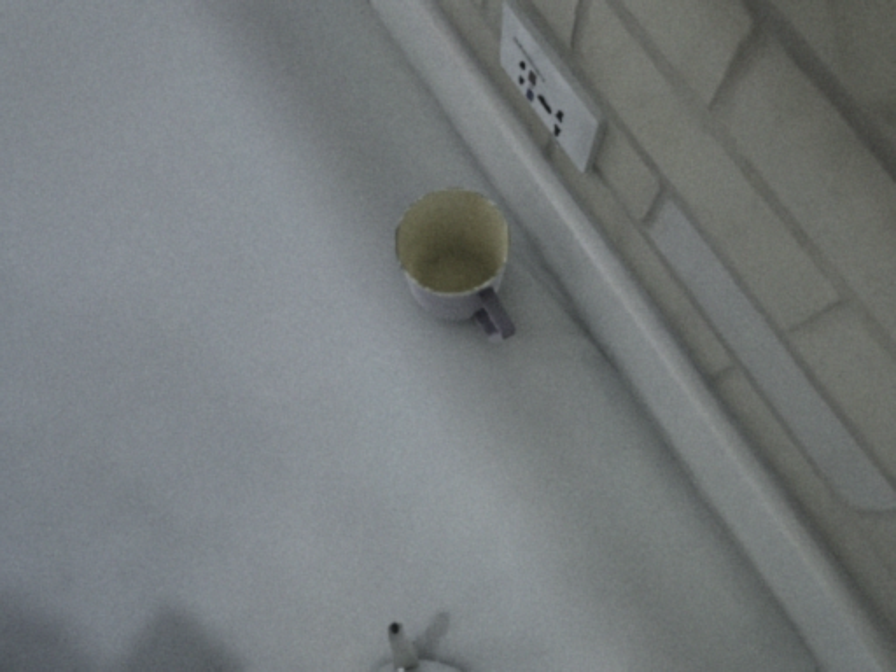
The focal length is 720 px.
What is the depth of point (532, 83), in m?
0.490
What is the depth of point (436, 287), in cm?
65.1
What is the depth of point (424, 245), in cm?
64.1
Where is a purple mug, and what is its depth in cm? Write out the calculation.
Position in the image: (450, 237)
Endpoints: (449, 187), (456, 318)
Size in the image = √((456 - 449)² + (318 - 187)²) = 131 px
Actual size ≈ 11.0 cm
Distance from the camera = focal length × actual size / size in the image = 720 × 11.0 / 131 = 60.5 cm
